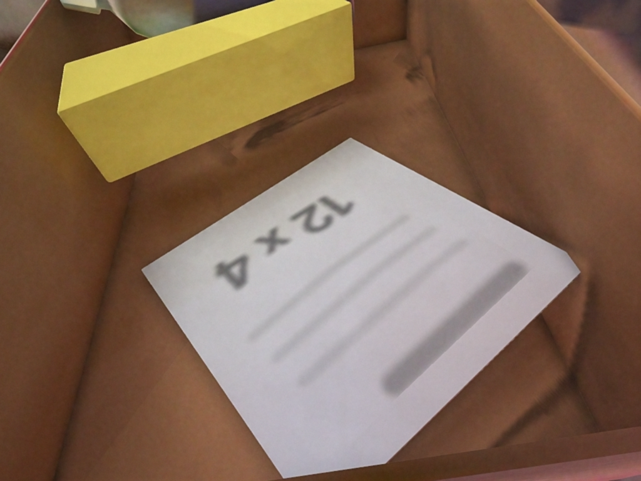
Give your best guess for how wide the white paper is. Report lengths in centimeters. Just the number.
13.9
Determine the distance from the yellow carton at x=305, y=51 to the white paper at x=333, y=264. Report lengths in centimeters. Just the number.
12.0
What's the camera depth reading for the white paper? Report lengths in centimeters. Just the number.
18.8
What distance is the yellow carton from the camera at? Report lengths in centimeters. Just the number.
22.0
